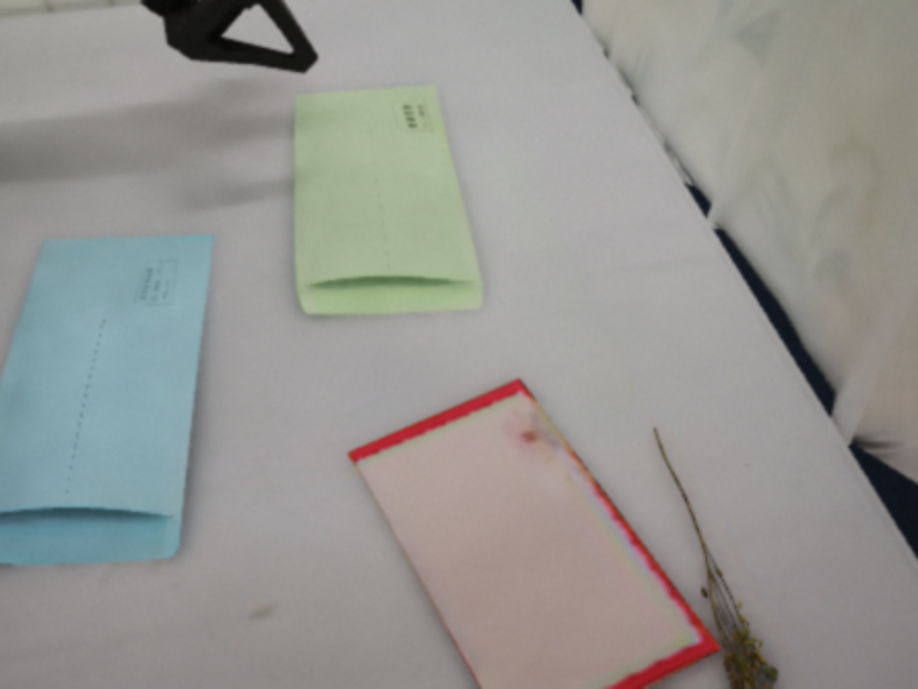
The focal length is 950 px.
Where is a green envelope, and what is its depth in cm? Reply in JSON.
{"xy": [355, 178], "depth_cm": 63.9}
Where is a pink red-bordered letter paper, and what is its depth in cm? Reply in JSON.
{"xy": [520, 545], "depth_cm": 45.8}
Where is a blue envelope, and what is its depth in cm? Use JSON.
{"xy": [95, 308], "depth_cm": 55.8}
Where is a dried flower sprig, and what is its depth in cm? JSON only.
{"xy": [743, 677], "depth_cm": 41.2}
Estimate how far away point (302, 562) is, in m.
0.458
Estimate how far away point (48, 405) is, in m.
0.497
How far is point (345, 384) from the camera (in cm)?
53.4
